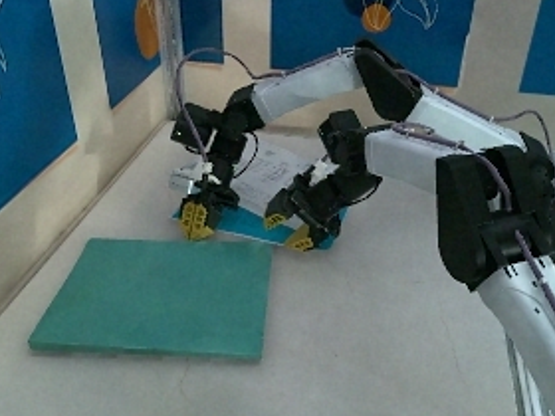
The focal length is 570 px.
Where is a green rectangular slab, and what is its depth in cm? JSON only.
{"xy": [181, 321], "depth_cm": 78.6}
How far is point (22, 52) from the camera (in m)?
0.82
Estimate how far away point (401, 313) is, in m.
0.83
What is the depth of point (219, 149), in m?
0.97
